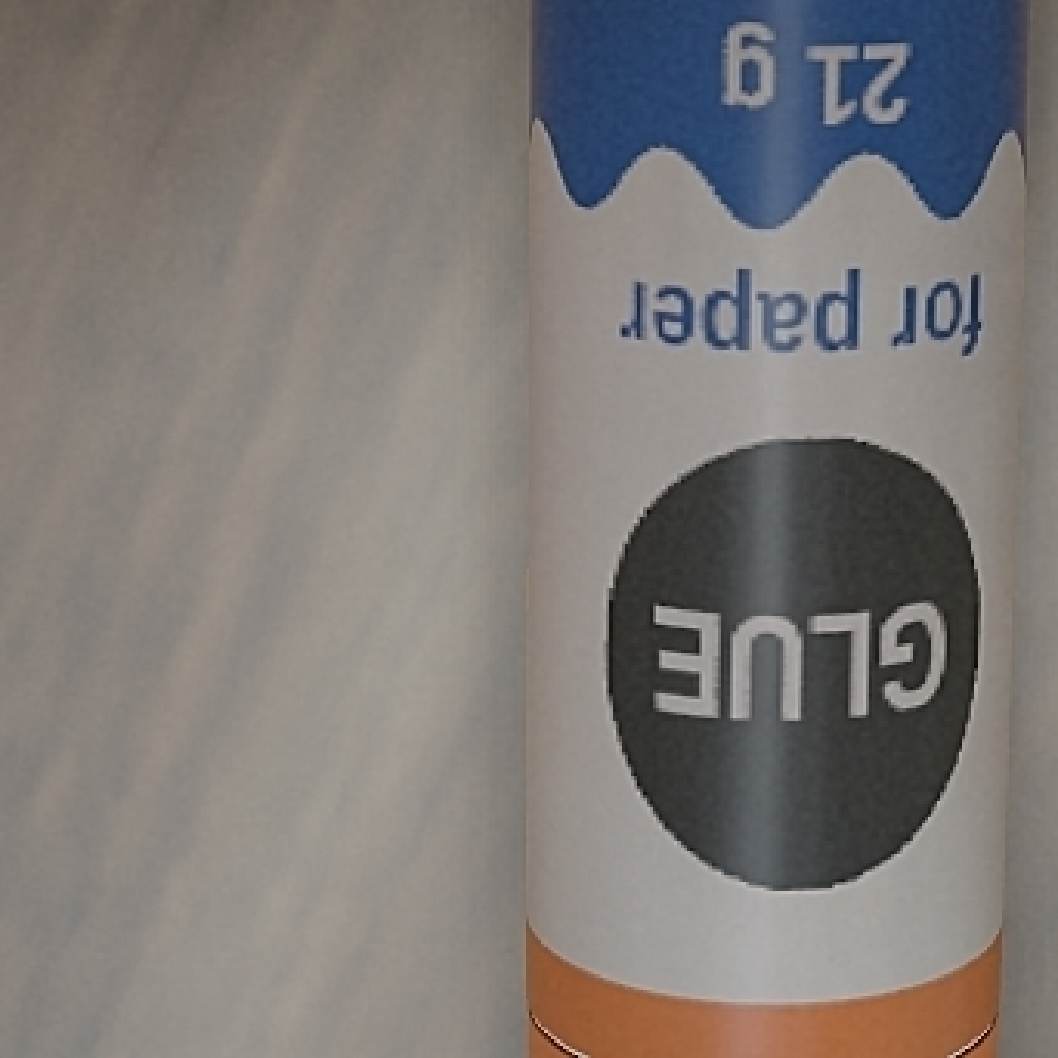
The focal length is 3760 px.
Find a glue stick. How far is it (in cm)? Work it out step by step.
Location: (827, 895)
Edge pixels: (529, 343), (1020, 348)
Apparent size = sqrt((1020 - 529)^2 + (348 - 343)^2) = 491 px
Actual size ≈ 2.7 cm
Depth = focal length * actual size / apparent size = 3760 * 2.7 / 491 = 20.7 cm
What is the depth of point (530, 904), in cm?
21.8
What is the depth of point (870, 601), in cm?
20.5
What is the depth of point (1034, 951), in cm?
23.7
